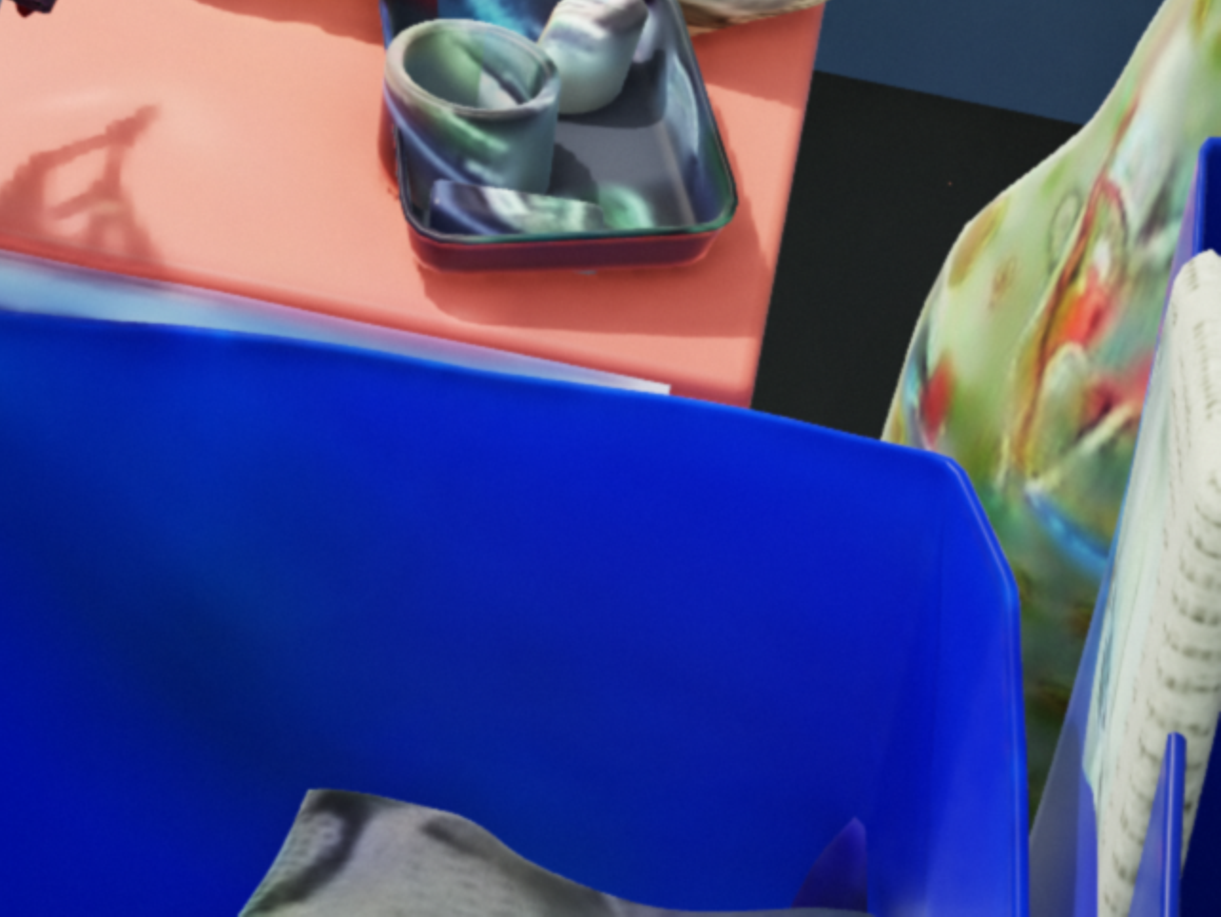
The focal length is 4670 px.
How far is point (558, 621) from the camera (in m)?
2.502
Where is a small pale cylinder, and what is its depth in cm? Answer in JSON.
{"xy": [592, 29], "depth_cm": 250.9}
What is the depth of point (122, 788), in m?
2.601
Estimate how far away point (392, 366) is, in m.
2.390
